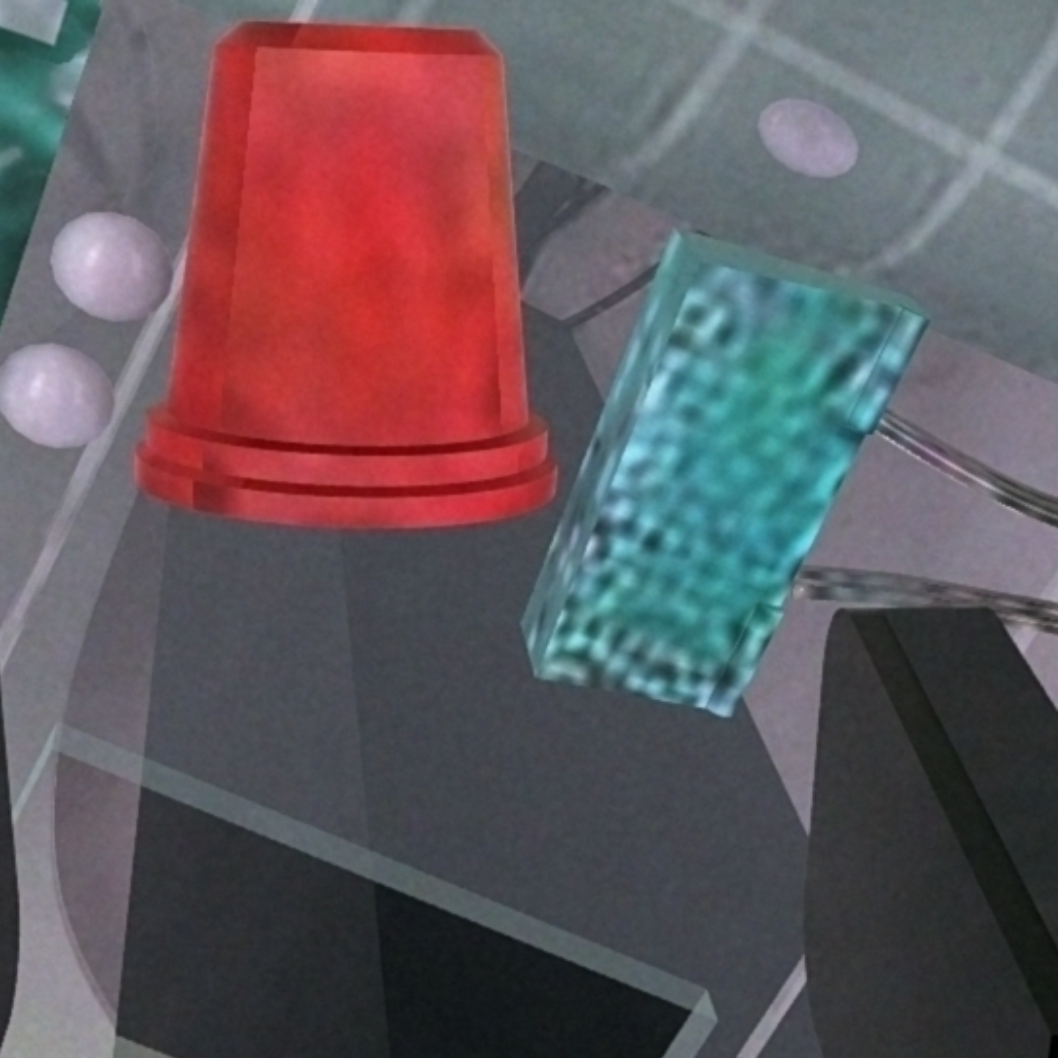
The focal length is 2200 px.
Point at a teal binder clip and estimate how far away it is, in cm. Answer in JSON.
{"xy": [768, 412], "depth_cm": 16.4}
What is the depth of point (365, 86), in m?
0.14
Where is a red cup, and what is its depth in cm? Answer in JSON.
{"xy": [302, 394], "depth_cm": 14.3}
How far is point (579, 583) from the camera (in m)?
0.17
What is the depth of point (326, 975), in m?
0.44
